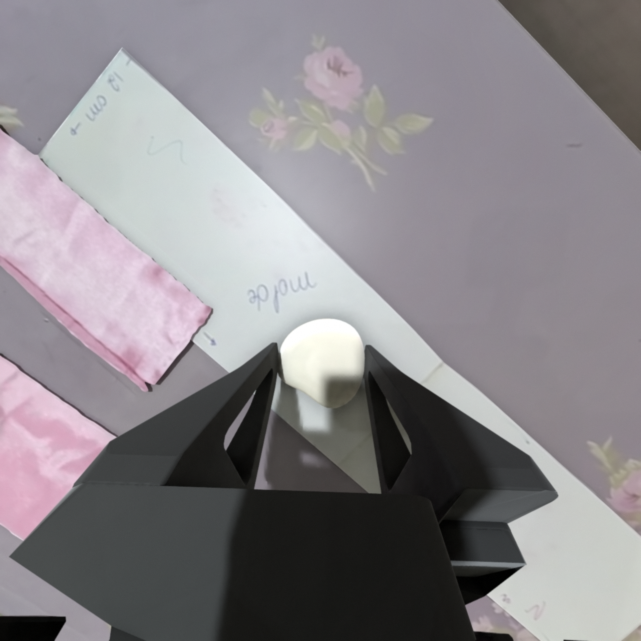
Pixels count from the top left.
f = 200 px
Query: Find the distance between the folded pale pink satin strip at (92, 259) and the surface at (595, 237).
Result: 32.2 centimeters
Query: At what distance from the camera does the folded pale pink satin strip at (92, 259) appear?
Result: 12.9 centimeters
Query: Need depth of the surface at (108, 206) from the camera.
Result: 12.8 centimeters
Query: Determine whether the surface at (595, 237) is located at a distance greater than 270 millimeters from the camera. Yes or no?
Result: no
